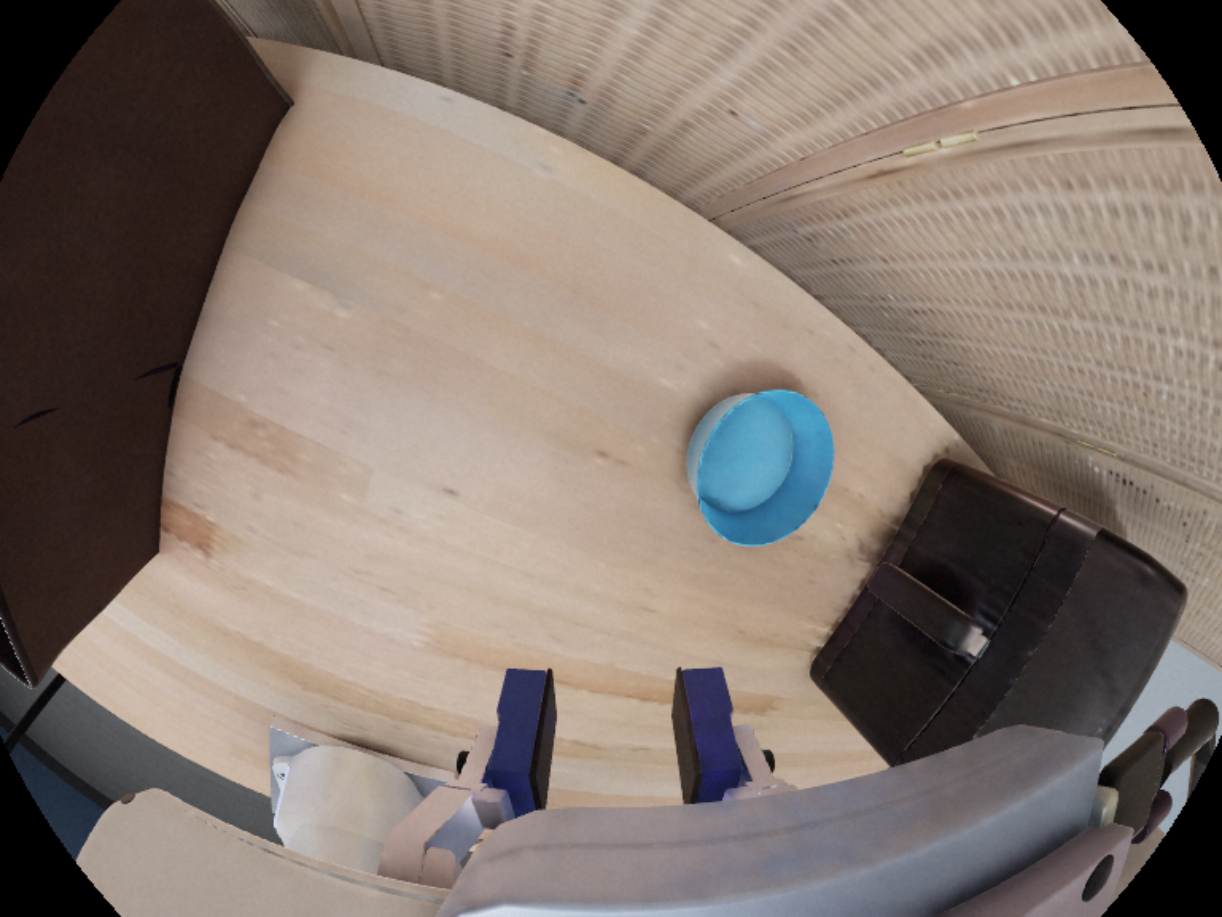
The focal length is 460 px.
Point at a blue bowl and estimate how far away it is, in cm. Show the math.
Position in the image: (758, 444)
Edge pixels: (760, 391), (760, 546)
Size in pixels = 546 - 391 = 155 px
Physical size: about 11.6 cm
Depth = focal length * physical size / size in pixels = 460 * 11.6 / 155 = 34.4 cm
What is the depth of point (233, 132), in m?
0.164
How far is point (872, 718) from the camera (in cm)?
34.8
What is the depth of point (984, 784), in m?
0.029
